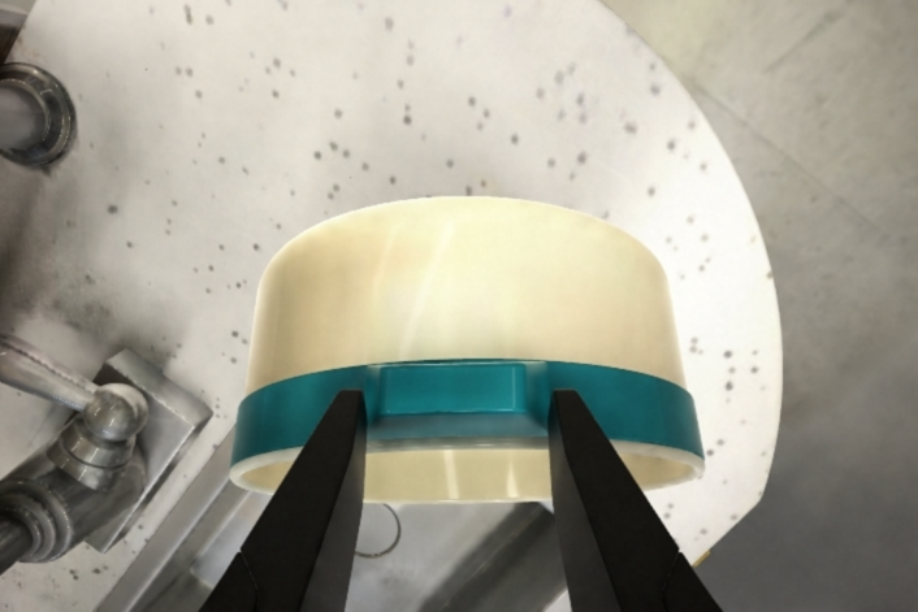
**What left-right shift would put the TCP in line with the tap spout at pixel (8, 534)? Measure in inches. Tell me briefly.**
Around 6.5 inches to the left.

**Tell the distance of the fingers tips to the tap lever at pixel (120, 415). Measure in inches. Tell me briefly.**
It measures 8.0 inches.

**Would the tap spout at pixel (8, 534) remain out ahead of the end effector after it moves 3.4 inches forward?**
no

